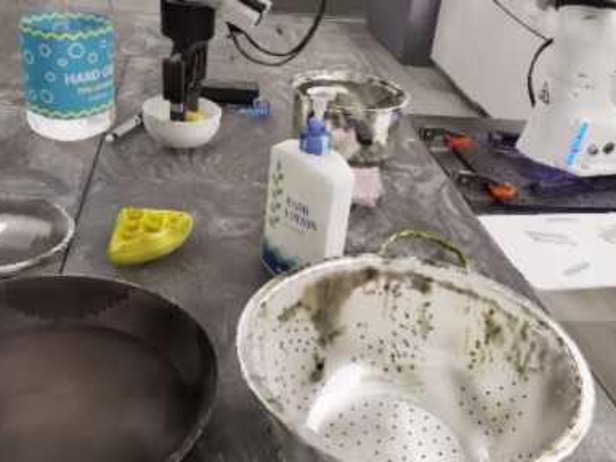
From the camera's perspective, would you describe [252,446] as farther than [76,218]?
No

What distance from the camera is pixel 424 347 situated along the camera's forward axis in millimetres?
601

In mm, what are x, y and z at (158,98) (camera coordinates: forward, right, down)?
(1064, -226, -199)

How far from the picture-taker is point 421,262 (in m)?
0.588

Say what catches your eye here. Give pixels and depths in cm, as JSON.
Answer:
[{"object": "white pump bottle", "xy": [324, 191], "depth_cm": 66.3}, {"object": "metal colander", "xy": [403, 334], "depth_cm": 60.3}, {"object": "hand sanitizer bottle", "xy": [53, 37], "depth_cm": 92.5}, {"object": "white bowl", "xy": [169, 133], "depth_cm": 99.4}, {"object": "white board", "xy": [555, 246], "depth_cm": 102.1}, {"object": "clear glass lid", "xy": [8, 243], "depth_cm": 71.8}]

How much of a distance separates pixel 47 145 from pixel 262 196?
0.321 m

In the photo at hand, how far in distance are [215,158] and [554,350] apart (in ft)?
2.033

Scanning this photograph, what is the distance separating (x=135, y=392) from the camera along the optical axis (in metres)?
0.577

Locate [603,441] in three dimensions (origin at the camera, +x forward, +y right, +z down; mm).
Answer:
(585, 248, 177)

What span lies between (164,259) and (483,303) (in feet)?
1.168

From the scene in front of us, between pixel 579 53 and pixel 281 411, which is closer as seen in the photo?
pixel 281 411

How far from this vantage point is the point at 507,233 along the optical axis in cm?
104.0

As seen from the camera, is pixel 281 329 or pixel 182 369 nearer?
pixel 281 329

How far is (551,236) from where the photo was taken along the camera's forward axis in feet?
3.422

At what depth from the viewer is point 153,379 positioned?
1.944 feet

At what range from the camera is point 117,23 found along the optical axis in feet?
5.308

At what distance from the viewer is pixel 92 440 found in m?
0.528

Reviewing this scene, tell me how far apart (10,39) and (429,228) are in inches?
38.96
